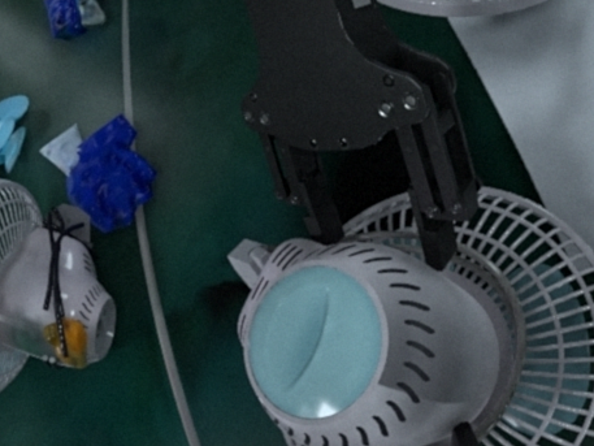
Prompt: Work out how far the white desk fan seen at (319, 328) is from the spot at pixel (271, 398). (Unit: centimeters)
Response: The segment joining the white desk fan seen at (319, 328) and the spot at pixel (271, 398) has a length of 3.1 centimeters.

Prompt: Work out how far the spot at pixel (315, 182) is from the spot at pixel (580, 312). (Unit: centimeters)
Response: The segment joining the spot at pixel (315, 182) and the spot at pixel (580, 312) has a length of 14.8 centimeters.

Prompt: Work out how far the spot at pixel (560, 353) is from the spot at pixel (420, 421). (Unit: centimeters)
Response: The segment joining the spot at pixel (560, 353) and the spot at pixel (420, 421) has a length of 9.2 centimeters.

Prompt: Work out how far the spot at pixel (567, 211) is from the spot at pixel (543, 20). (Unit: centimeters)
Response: The segment joining the spot at pixel (567, 211) and the spot at pixel (543, 20) has a length of 14.9 centimeters.

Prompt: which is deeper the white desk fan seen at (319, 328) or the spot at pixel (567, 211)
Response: Checking the white desk fan seen at (319, 328) against the spot at pixel (567, 211), the farther from the camera turns out to be the spot at pixel (567, 211).

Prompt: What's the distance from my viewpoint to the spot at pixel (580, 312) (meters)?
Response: The spot at pixel (580, 312) appears at a camera distance of 0.198 meters.

